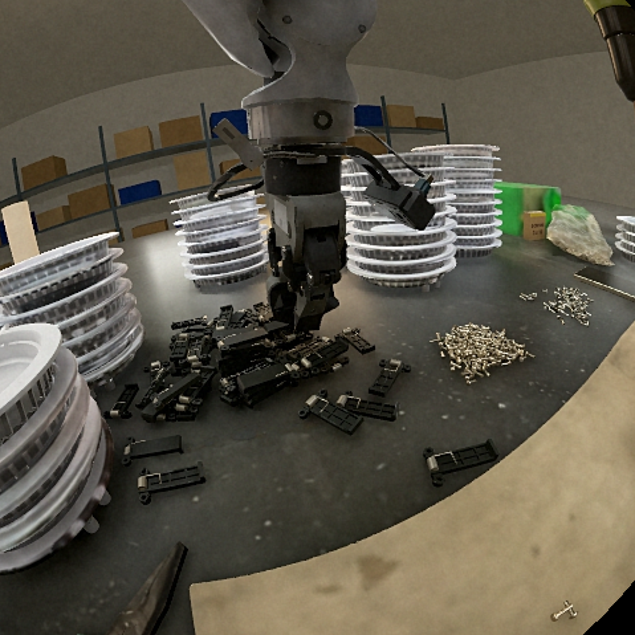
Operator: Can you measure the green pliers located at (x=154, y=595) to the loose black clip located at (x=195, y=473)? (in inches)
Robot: 3.6 inches
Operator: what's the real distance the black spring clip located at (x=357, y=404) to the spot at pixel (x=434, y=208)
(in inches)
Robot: 6.9 inches
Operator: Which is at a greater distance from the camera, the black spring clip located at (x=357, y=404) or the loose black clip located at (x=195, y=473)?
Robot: the black spring clip
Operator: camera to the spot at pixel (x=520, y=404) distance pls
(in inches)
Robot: 8.2 inches
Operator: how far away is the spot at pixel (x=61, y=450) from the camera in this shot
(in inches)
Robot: 4.3 inches
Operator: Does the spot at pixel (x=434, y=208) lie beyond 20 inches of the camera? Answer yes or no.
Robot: no
